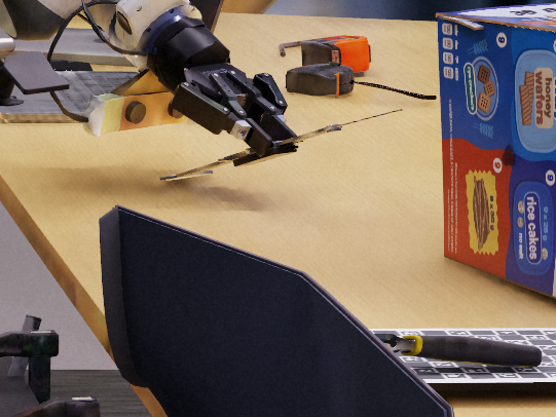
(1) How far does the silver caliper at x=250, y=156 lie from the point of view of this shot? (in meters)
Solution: 2.71
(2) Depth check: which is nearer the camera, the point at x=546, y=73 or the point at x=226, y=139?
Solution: point at x=546, y=73
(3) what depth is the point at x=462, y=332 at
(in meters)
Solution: 2.20
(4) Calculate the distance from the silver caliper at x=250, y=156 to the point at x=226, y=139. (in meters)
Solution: 0.36
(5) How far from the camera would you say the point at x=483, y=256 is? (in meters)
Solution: 2.43
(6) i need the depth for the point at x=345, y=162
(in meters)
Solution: 2.95
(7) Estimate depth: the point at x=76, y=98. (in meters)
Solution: 3.22
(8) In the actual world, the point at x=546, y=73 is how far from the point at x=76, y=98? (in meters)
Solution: 1.01
